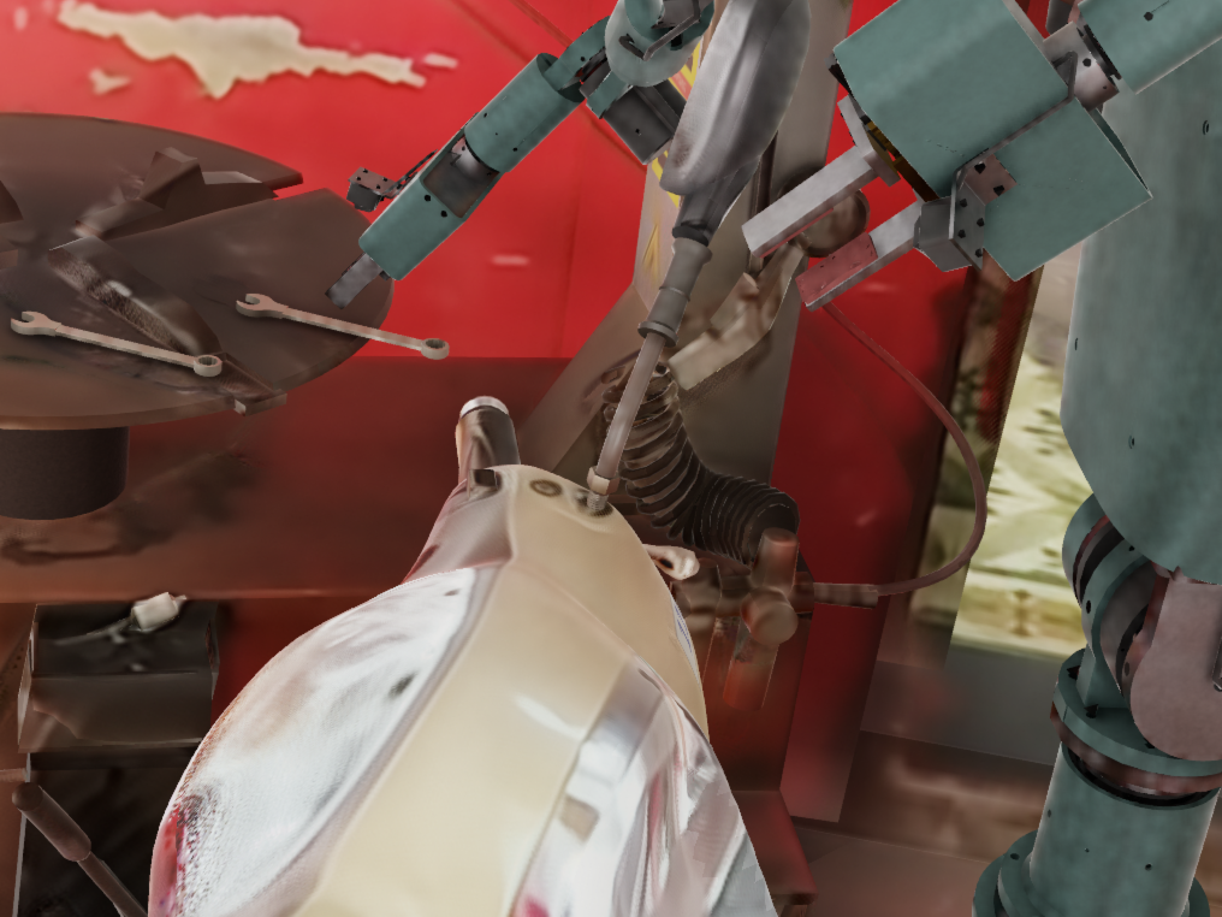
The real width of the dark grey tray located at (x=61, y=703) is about 15 cm.
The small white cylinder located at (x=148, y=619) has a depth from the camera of 194 cm.
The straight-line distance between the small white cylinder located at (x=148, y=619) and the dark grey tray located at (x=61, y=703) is 9 cm.
